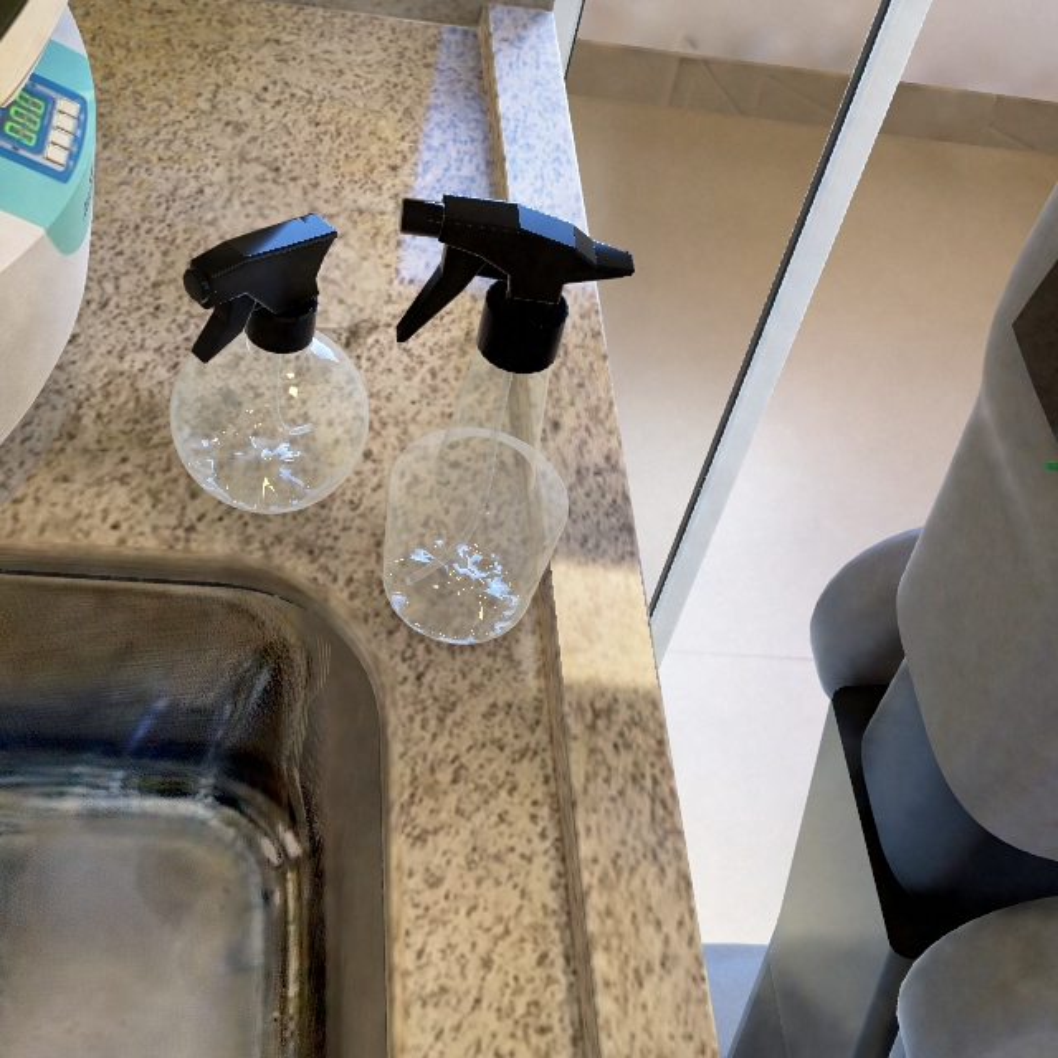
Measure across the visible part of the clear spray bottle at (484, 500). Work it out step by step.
Real span ≈ 8.4 cm
Endpoints: (390, 477), (566, 521)
Apparent span = sqrt((566 - 390)^2 + (521 - 477)^2) = 181 px
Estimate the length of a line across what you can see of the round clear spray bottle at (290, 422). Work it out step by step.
Real span ≈ 9.5 cm
Endpoints: (170, 419), (368, 424)
Apparent span = sqrt((368 - 170)^2 + (424 - 419)^2) = 198 px
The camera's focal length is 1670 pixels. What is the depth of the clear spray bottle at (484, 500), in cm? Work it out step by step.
Distance = focal length * real span / apparent span = 1670 * 8.4 / 181 = 77.5 cm
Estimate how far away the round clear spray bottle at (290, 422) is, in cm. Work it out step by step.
Distance = focal length * real span / apparent span = 1670 * 9.5 / 198 = 80.1 cm
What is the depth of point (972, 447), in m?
0.684
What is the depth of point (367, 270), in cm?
97.7
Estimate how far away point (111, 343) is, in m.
0.896
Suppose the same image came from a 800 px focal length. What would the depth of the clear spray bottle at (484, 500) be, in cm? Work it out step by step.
Distance = focal length * real span / apparent span = 800 * 8.4 / 181 = 37.1 cm
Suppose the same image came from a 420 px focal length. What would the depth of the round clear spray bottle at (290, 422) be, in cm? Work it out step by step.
Distance = focal length * real span / apparent span = 420 * 9.5 / 198 = 20.2 cm
